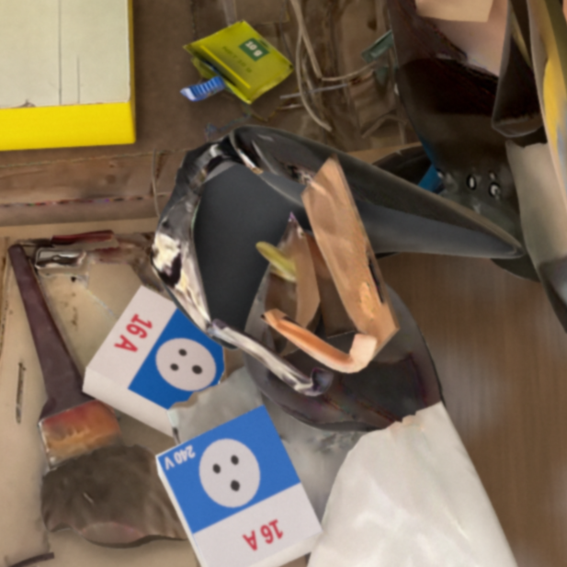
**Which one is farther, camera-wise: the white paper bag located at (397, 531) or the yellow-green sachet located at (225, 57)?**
yellow-green sachet

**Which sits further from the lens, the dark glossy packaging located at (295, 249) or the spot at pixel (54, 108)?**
spot at pixel (54, 108)

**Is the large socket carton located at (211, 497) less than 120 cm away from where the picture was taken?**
Yes.

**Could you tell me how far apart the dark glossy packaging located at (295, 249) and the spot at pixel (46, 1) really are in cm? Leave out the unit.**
32.8

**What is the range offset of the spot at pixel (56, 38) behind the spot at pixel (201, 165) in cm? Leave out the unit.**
21.5

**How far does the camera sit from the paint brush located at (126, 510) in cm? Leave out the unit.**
98.4

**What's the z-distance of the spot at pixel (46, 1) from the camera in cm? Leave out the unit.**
107.5

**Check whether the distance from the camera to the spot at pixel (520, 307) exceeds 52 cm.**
Yes.

